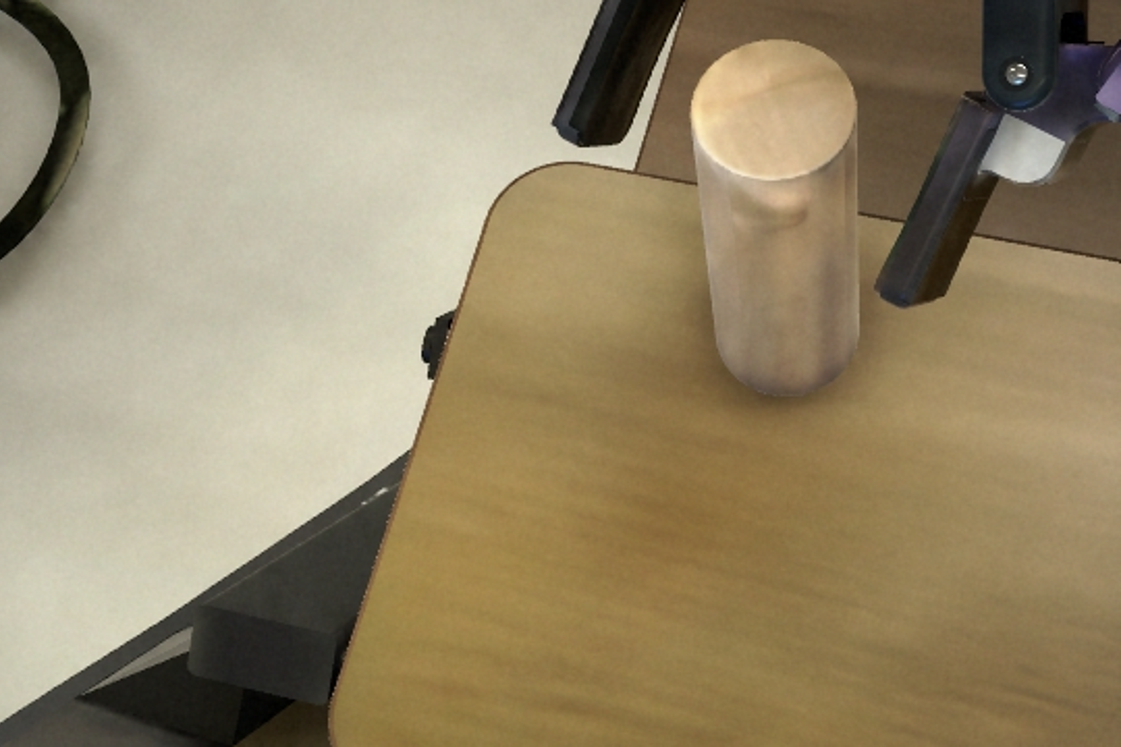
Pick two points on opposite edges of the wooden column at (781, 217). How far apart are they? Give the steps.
Physical span ~ 2.9 cm
Opposite edges: (702, 218), (857, 217)
Span in pixels = sqrt((857 - 702)**2 + (218 - 217)**2) = 155 px
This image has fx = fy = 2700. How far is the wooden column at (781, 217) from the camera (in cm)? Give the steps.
Depth = focal length * physical span / span in pixels = 2700 * 2.9 / 155 = 50.5 cm
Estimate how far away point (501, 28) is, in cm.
160.3
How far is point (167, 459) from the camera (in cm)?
150.6
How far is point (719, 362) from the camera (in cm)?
55.8
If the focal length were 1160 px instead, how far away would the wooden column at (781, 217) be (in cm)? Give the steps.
Depth = focal length * physical span / span in pixels = 1160 * 2.9 / 155 = 21.7 cm
